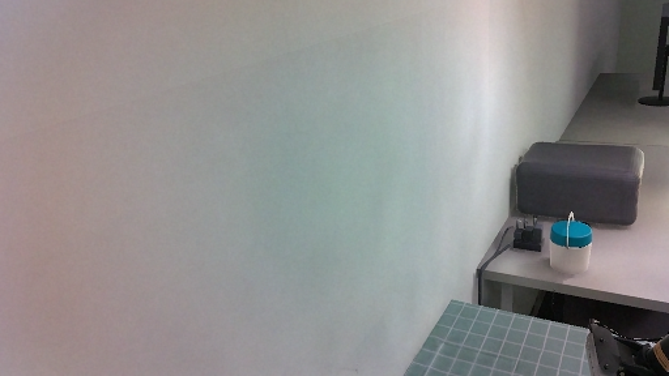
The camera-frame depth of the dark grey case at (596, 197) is 63in.
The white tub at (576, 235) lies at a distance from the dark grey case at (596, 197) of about 11in.
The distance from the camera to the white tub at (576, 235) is 55in.
